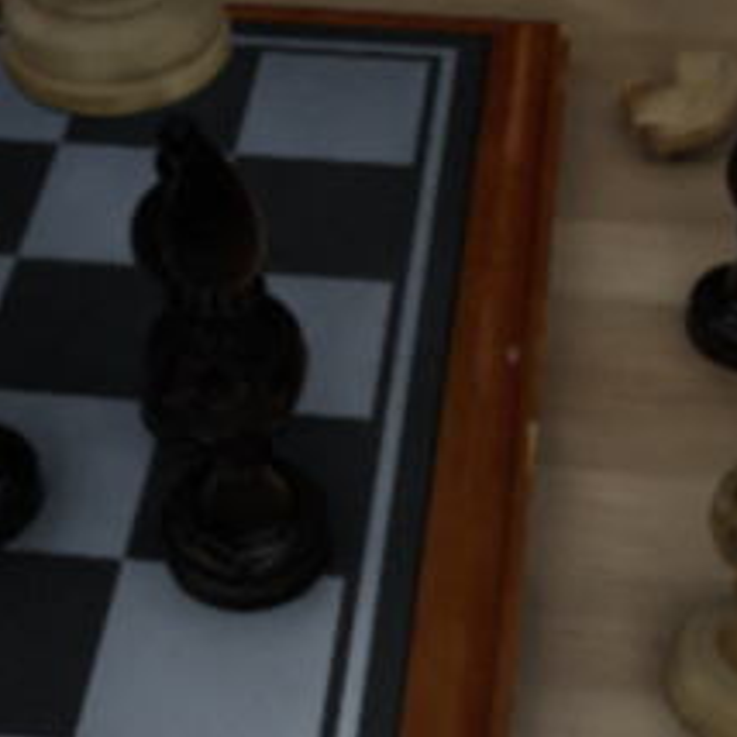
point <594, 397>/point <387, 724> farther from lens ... Point <594, 397>
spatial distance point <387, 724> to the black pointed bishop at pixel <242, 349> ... 68mm
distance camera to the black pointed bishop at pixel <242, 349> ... 287mm
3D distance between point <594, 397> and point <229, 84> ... 117mm
